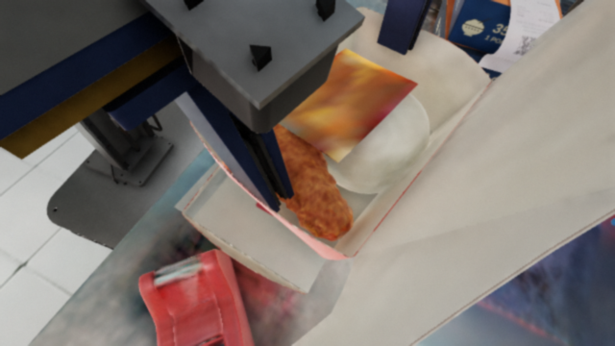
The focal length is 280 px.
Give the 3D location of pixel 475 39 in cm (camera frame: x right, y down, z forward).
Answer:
(22.1, -17.6, 37.1)

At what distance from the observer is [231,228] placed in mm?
221

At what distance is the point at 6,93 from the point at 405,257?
0.10m

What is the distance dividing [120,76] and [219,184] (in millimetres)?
185

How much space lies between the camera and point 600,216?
0.129 ft

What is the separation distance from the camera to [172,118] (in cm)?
95.5

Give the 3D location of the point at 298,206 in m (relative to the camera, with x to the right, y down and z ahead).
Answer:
(-0.006, 0.022, 0.183)

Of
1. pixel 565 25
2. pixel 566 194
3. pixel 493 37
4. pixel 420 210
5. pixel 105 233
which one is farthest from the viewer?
pixel 105 233

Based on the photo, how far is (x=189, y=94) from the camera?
0.259 ft

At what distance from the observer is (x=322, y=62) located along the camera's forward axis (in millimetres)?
56

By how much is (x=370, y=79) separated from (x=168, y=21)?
18.4cm

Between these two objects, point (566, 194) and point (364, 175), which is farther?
point (364, 175)

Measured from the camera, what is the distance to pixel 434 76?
0.773 ft

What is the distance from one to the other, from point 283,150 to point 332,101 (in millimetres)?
51

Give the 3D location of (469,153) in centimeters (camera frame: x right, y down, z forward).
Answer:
(6.7, -0.8, 11.7)

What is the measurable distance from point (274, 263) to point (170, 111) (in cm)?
92.1

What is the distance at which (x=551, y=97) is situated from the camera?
0.307 feet

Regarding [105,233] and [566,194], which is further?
[105,233]

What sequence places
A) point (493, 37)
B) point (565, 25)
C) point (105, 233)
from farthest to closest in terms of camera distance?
point (105, 233) → point (493, 37) → point (565, 25)

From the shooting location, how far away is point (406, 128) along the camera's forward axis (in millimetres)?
193

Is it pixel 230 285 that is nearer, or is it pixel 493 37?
pixel 230 285

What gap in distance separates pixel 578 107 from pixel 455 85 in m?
0.17

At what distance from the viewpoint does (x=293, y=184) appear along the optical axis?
0.18m
